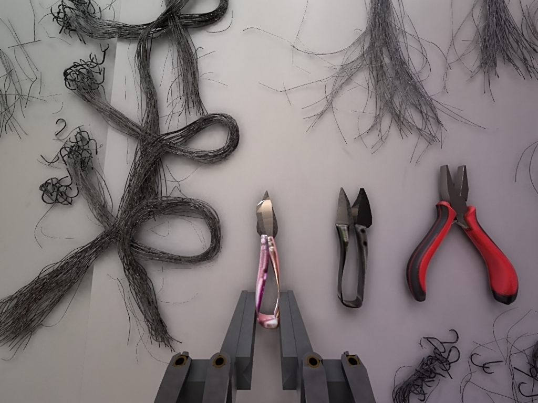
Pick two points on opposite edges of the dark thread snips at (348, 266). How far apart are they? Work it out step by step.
True size ~ 9.2 cm
Edges: (344, 305), (356, 198)
Size in the image = sqrt((356 - 344)**2 + (305 - 198)**2) = 108 px
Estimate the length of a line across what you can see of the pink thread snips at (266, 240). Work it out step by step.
True size ~ 10.6 cm
Edges: (266, 190), (267, 329)
Size in the image = sqrt((267 - 266)**2 + (329 - 190)**2) = 139 px
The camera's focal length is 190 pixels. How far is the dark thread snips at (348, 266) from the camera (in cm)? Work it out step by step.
Depth = focal length * true size / size in the image = 190 * 9.2 / 108 = 16.2 cm
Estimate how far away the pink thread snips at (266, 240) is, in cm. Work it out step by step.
Depth = focal length * true size / size in the image = 190 * 10.6 / 139 = 14.5 cm
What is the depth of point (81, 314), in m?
0.18
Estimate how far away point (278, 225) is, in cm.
17.2
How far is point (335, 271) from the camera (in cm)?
16.9
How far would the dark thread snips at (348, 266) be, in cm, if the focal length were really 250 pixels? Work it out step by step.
Depth = focal length * true size / size in the image = 250 * 9.2 / 108 = 21.3 cm
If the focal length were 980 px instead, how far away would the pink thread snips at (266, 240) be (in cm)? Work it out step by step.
Depth = focal length * true size / size in the image = 980 * 10.6 / 139 = 74.7 cm
